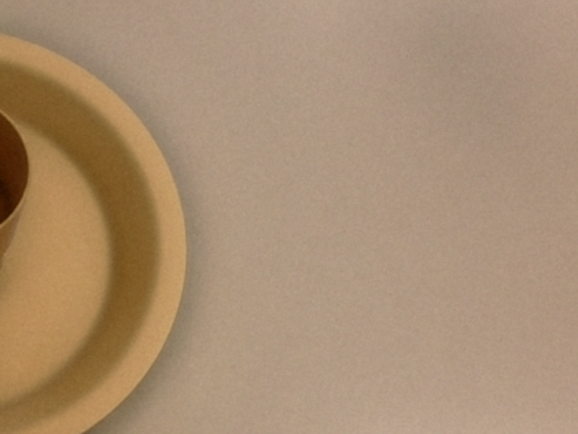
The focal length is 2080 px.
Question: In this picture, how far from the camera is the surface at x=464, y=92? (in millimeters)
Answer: approximately 787 mm

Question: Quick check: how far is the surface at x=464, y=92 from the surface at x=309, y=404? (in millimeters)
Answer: approximately 141 mm

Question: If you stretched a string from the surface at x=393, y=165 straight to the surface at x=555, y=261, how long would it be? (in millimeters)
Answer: approximately 69 mm

